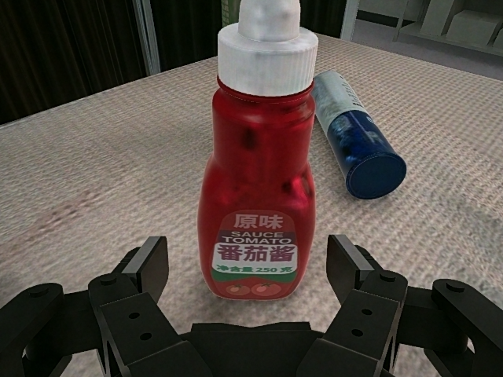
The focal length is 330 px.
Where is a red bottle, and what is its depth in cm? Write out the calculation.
Pixel: (247, 214)
Endpoints: (202, 185), (315, 190)
Size in the image = √((315 − 202)² + (190 − 185)²) = 113 px
Physical size ≈ 5.2 cm
Depth = focal length × physical size / size in the image = 330 × 5.2 / 113 = 15.2 cm
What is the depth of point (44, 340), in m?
0.10
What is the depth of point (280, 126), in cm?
11.9
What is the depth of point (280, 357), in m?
0.07
